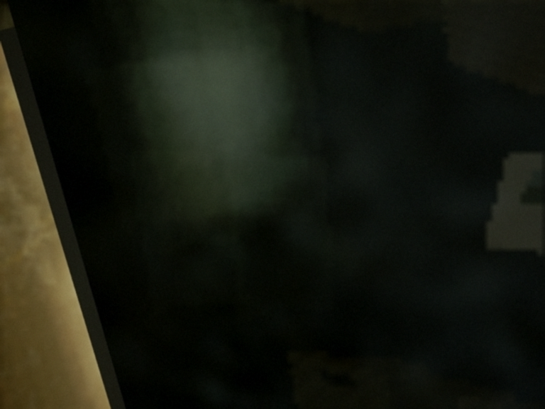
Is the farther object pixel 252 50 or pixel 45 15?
pixel 45 15

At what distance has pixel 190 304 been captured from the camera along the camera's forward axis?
4.281ft

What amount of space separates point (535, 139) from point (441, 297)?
1.236 feet

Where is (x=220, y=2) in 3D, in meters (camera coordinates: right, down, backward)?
(-0.108, -0.417, -1.020)

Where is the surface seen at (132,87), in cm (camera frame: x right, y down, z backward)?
(-32.7, -27.2, -115.1)

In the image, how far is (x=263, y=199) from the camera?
1.134m

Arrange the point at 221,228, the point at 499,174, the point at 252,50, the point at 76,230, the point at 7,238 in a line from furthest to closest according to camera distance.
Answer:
the point at 7,238, the point at 76,230, the point at 221,228, the point at 252,50, the point at 499,174

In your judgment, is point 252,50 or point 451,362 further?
point 451,362

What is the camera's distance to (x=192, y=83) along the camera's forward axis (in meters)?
1.098

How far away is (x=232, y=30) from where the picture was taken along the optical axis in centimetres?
103.0

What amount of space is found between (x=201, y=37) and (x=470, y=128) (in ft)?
1.907

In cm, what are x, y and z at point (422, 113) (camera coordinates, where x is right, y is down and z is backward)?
(29.2, -17.8, -96.0)

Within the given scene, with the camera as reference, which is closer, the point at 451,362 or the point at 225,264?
the point at 451,362

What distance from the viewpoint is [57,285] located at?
224.3 centimetres

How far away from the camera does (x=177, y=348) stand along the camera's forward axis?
1.370m

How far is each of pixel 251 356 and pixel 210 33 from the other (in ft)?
2.639

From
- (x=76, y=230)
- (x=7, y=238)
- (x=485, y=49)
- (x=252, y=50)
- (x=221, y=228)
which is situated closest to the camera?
(x=485, y=49)

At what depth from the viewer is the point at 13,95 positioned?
2.065 meters

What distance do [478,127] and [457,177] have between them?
0.104 meters

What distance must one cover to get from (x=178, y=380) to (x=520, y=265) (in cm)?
95.1

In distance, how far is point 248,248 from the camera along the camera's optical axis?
46.85 inches

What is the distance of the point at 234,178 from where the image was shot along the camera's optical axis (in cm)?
114.1

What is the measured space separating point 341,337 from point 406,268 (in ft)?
0.809
